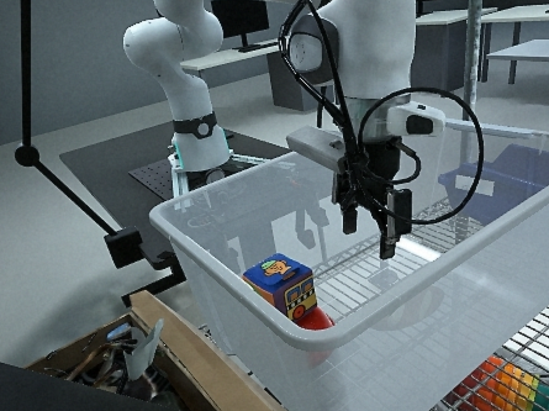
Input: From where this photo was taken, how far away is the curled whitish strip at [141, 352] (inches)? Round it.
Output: 14 inches.
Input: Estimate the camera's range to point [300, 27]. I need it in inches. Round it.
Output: 22 inches.
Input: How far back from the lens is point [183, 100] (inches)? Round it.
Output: 45 inches.
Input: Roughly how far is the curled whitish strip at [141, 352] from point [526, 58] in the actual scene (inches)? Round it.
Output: 90 inches.
